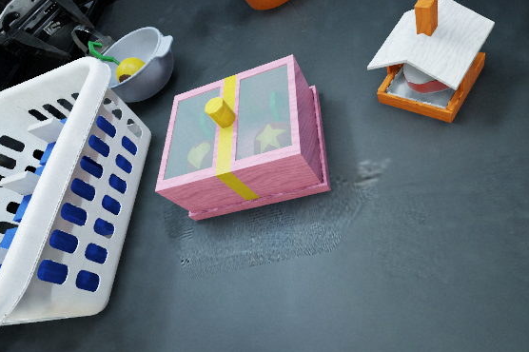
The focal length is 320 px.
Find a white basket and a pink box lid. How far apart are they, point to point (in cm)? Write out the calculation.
White basket: pixel (26, 250), depth ≈ 23.1 cm
Pink box lid: pixel (213, 163), depth ≈ 27.2 cm
Difference in the image plane ≈ 14.0 cm
Depth difference = 27.2 - 23.1 = 4.1 cm
Straight-line distance = sqrt(difference in the image plane^2 + depth difference^2) = sqrt(14.0^2 + 4.1^2) = 14.6 cm
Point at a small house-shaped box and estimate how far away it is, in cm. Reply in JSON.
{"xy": [458, 43], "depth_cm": 25.2}
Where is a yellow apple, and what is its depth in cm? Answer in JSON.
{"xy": [123, 67], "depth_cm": 44.3}
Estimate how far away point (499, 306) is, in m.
0.207
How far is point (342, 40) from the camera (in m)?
0.389
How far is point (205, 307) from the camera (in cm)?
27.9
